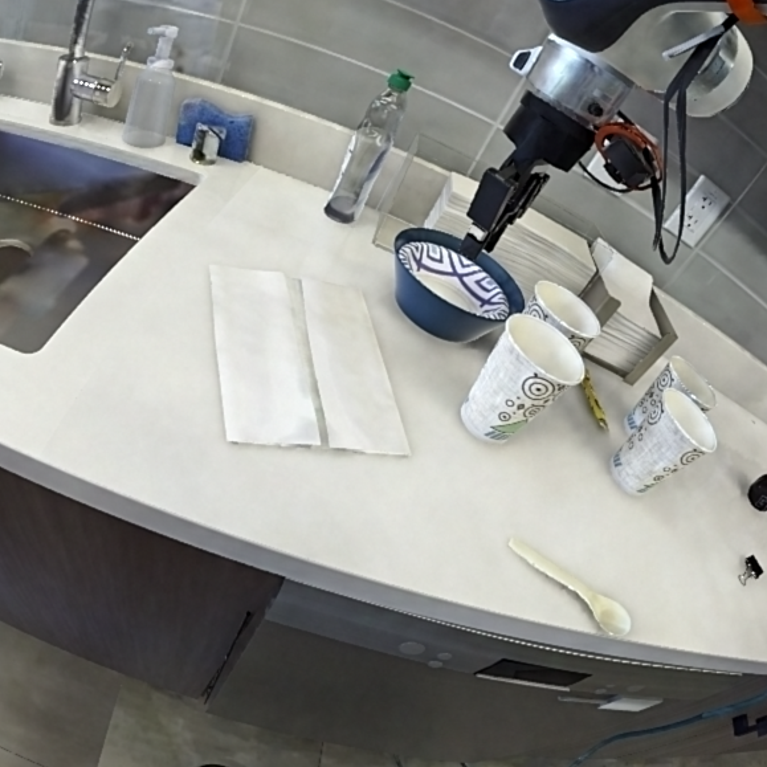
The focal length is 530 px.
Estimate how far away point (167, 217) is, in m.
0.55
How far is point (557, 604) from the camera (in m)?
0.43
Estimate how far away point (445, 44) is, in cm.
57.7
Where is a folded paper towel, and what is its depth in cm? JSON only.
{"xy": [322, 392], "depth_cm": 47.0}
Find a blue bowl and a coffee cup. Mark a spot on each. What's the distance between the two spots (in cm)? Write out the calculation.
Blue bowl: at (449, 321), depth ≈ 56.1 cm
Coffee cup: at (501, 391), depth ≈ 47.3 cm
Gap in the image plane ≈ 9.0 cm
Depth gap = 56.1 − 47.3 = 8.8 cm
Distance = √(gap in the image plane² + depth gap²) = √(9.0² + 8.8²) = 12.6 cm
